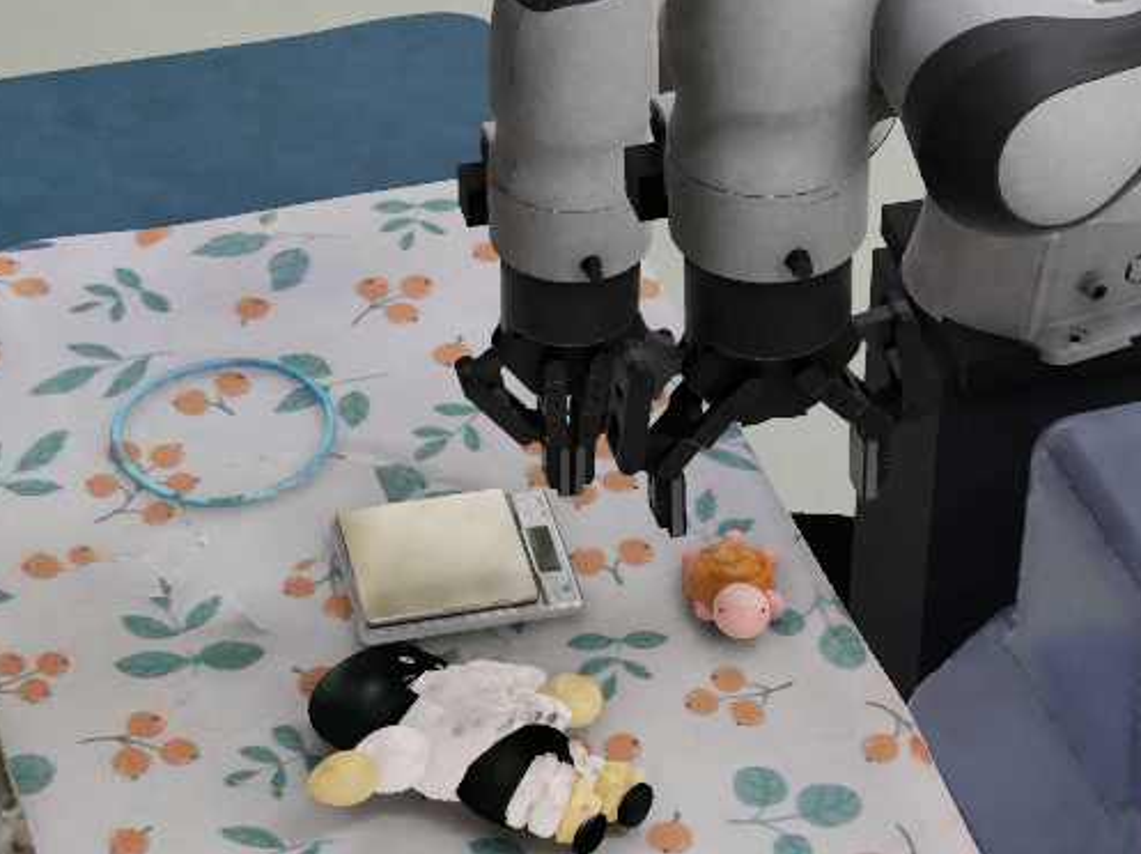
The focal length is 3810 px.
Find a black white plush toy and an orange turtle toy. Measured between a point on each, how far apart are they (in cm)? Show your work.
Black white plush toy: pixel (487, 717), depth ≈ 199.5 cm
Orange turtle toy: pixel (740, 595), depth ≈ 212.9 cm
Difference in the image plane ≈ 14.1 cm
Depth difference = 212.9 − 199.5 = 13.4 cm
Straight-line distance = √(difference in the image plane² + depth difference²) = √(14.1² + 13.4²) = 19.5 cm
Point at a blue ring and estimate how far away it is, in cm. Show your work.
Location: (159, 490)
Opposite edges: (110, 432), (336, 432)
Size in pixels = 336 − 110 = 226 px
Real size ≈ 13.4 cm
Distance from the camera = focal length × real size / size in pixels = 3810 × 13.4 / 226 = 225.9 cm
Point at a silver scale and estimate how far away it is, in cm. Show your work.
Location: (508, 577)
Opposite edges: (344, 579), (564, 546)
Size in pixels = √((564 − 344)² + (579 − 546)²) = 222 px
Real size ≈ 12.8 cm
Distance from the camera = focal length × real size / size in pixels = 3810 × 12.8 / 222 = 219.7 cm
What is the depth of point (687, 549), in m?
2.19
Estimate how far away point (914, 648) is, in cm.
249.6
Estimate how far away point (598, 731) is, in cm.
208.6
